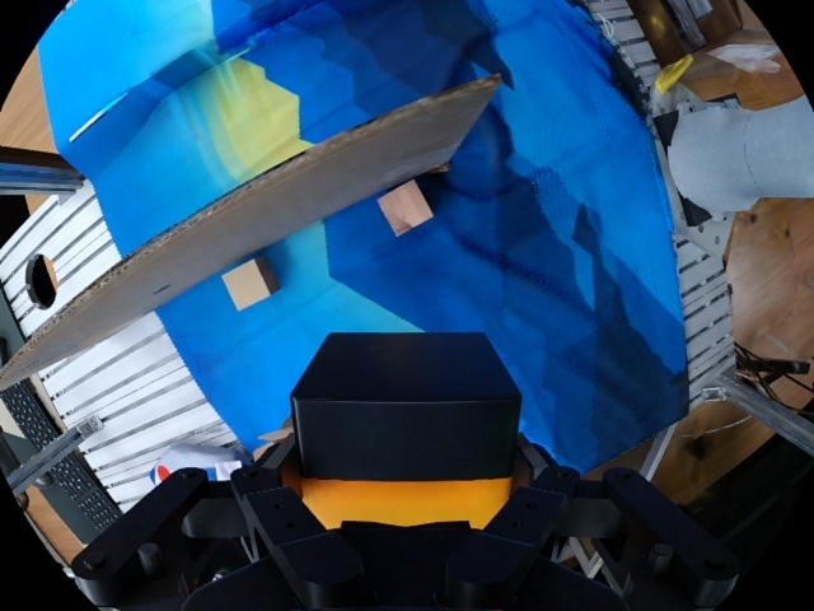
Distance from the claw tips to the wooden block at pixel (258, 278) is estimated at thirty-six centimetres.
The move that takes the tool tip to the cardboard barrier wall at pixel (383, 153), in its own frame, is two centimetres left, seventeen centimetres up and fourteen centimetres forward.
